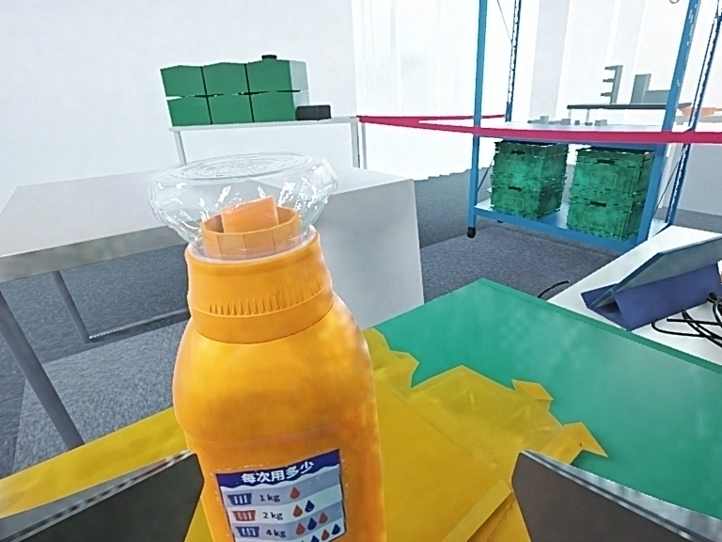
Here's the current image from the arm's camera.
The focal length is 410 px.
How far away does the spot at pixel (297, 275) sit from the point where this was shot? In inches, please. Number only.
5.6
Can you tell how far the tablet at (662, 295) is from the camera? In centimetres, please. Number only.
61.8
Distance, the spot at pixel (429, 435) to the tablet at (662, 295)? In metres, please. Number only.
0.457
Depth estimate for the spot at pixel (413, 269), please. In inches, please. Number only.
68.5
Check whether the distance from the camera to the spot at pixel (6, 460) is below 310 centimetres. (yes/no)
yes
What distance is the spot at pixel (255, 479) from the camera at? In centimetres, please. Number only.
16.7
